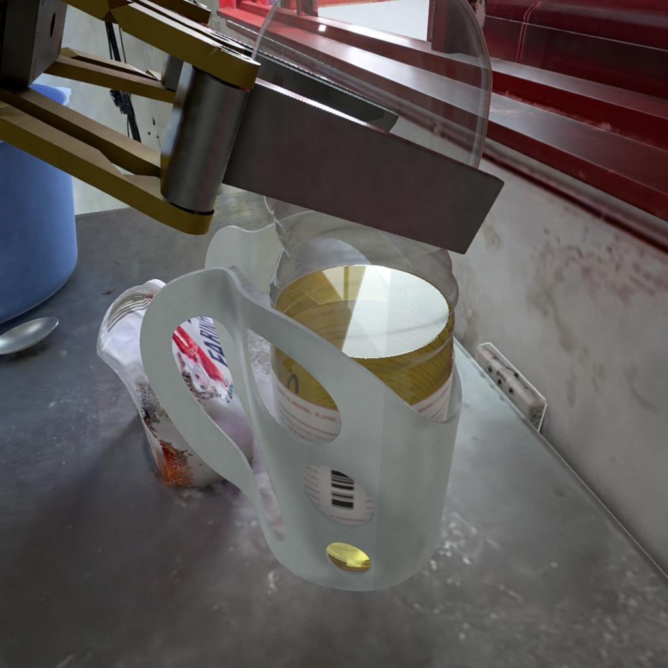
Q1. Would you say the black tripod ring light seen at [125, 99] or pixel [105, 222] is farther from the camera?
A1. black tripod ring light seen at [125, 99]

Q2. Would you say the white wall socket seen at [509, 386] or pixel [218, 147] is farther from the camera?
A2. white wall socket seen at [509, 386]

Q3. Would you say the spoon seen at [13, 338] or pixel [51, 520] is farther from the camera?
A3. spoon seen at [13, 338]

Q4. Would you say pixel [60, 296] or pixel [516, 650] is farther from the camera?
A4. pixel [60, 296]

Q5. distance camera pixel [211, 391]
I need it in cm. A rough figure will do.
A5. 32

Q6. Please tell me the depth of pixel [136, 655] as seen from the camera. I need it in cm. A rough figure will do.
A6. 28

